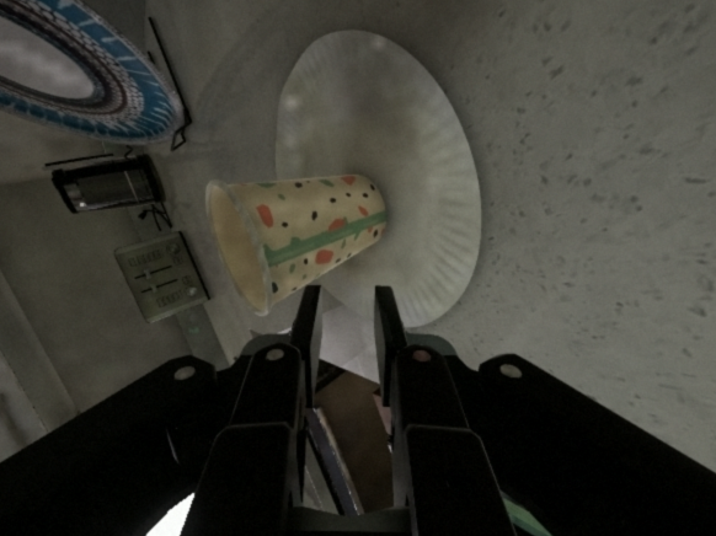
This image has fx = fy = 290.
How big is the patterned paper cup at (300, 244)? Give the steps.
Real span ≈ 12.1 cm
Endpoints: (216, 248), (373, 242)
Span in pixels = sqrt((373 - 216)^2 + (248 - 242)^2) = 157 px
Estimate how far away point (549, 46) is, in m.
0.125
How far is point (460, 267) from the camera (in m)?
0.187
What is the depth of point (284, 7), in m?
0.239
